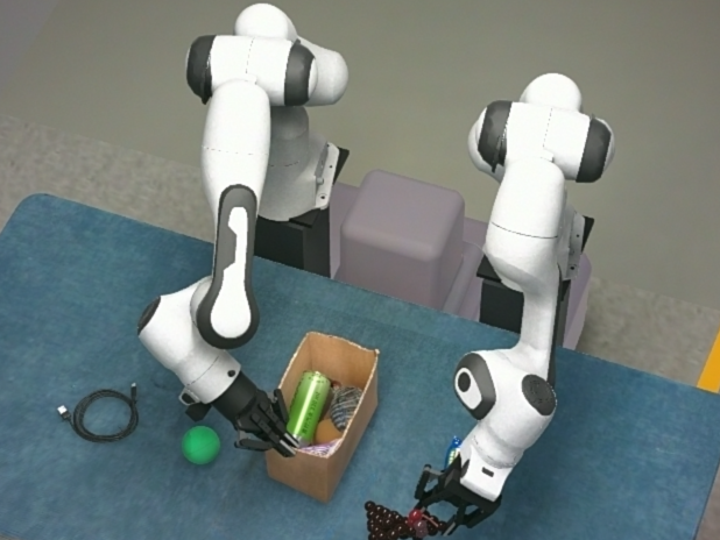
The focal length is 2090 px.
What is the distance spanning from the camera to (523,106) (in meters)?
3.316

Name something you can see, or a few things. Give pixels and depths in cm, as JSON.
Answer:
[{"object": "dark grapes", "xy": [390, 525], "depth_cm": 342.6}, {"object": "green ball", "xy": [198, 441], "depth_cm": 360.8}, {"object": "cardboard box", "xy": [347, 367], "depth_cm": 367.2}]

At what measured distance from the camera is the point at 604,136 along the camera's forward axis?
329.6cm

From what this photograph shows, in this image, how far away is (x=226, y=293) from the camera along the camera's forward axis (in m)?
3.304

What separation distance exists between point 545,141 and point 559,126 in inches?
1.32

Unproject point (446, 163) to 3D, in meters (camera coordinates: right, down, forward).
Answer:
(0.211, -0.259, 5.085)

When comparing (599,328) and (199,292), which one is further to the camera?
(599,328)

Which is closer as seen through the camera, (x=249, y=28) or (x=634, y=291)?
(x=249, y=28)

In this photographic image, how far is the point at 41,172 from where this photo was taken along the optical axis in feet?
16.623

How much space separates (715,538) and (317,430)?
1.183m

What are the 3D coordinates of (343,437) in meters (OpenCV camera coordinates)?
(-0.028, 0.280, 3.500)

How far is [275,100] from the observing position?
3.421m

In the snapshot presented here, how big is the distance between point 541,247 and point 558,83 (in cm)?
29.7

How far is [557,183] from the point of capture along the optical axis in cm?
324.1

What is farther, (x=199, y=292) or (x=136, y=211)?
(x=136, y=211)

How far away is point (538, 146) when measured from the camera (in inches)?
129.34

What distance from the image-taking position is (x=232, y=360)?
3.430 metres

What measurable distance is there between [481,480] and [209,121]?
0.718m
